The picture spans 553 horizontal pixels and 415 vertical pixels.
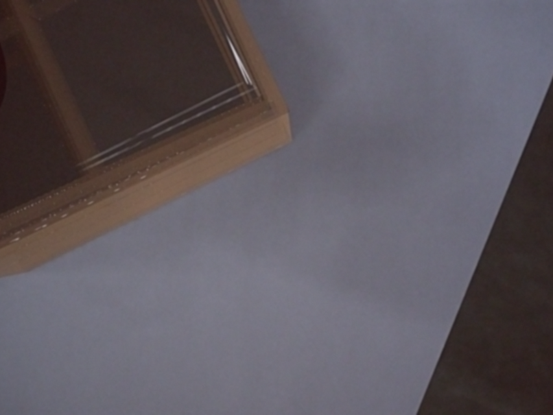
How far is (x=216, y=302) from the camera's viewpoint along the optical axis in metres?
0.324

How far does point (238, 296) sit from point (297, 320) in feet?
0.090

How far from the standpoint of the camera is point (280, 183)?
323 millimetres

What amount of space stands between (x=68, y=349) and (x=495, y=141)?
0.208 metres

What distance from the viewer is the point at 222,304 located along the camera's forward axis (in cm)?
32.3

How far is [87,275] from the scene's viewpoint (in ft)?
1.068

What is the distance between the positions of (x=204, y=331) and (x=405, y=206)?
0.103 m

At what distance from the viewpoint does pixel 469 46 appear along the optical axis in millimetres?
321

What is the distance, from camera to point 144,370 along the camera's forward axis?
1.064ft

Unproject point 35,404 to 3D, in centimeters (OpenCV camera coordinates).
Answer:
(-10.6, 8.7, 32.6)

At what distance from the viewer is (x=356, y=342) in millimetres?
321

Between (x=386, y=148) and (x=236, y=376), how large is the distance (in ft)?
0.390

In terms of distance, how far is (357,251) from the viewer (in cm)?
32.2

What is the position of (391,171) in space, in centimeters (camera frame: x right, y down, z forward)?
(5.0, -1.6, 32.2)

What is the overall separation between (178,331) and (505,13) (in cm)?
19.9

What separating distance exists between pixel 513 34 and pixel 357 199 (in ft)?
0.322

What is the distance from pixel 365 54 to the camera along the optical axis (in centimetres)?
32.3

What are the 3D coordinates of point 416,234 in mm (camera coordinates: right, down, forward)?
(61, 12, 321)
